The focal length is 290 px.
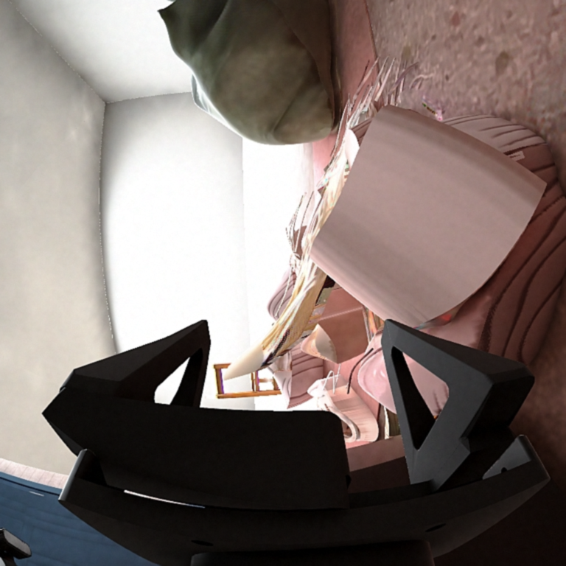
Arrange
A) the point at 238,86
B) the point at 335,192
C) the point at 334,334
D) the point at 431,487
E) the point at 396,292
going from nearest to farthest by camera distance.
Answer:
the point at 431,487 → the point at 396,292 → the point at 335,192 → the point at 334,334 → the point at 238,86

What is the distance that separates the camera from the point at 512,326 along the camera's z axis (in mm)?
203

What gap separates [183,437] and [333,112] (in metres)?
0.79

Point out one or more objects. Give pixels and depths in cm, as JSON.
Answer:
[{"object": "wooden stool", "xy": [217, 388], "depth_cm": 172.3}, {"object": "pale flat block", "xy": [426, 225], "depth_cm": 21.1}]

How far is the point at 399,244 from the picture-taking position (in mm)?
233

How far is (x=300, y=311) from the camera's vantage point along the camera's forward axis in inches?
18.29

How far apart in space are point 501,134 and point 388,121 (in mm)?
125

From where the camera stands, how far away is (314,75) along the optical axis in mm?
634

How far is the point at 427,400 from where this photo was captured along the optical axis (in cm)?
26.6

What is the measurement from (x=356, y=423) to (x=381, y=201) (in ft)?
1.75

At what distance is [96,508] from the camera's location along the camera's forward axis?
0.107 feet

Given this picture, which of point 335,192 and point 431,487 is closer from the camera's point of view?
point 431,487

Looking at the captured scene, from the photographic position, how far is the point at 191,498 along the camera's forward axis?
0.04m

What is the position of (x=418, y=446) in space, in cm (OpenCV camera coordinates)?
(5.4, 6.5, 9.5)

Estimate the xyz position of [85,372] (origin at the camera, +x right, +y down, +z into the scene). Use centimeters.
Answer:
(-5.2, 2.3, 6.2)

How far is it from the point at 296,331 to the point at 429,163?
1.064 ft

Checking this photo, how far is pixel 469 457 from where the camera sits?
0.204 ft

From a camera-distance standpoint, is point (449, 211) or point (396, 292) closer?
point (449, 211)
